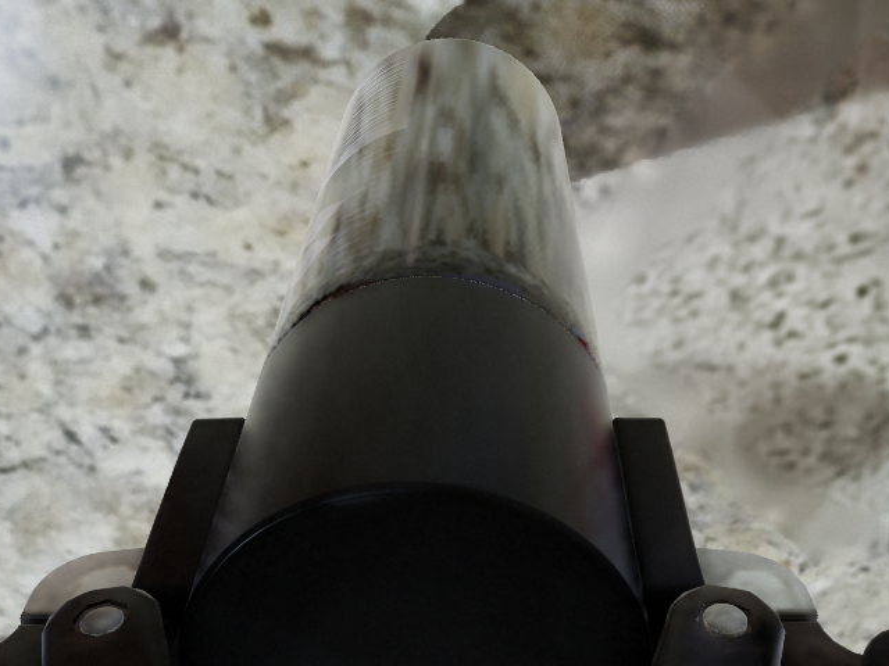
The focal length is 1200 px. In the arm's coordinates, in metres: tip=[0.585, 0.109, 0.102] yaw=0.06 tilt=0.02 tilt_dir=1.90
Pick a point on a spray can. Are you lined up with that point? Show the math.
Spray can: at (445, 138)
Going straight down, the gripper lands at: (451, 176)
Offset right in the picture ≈ 0.001 m
Offset up in the picture ≈ 0.029 m
Picture right, in the arm's axes = (cos(yaw), sin(yaw)) = (cos(0.06), sin(0.06)) = (0.998, 0.060)
Picture up, in the arm's axes = (-sin(yaw), cos(yaw)) = (-0.060, 0.998)
Move = offset right * picture right + offset up * picture up = 0.001 * (0.998, 0.060) + 0.029 * (-0.060, 0.998) = (-0.001, 0.029) m
Goal = tip + move = (0.585, 0.109) + (-0.001, 0.029) = (0.584, 0.138) m
Length of the move = sqrt((-0.001)^2 + 0.029^2) = 0.029 m
Lined up (within 0.02 m)? 0.029 >= 0.02, so no
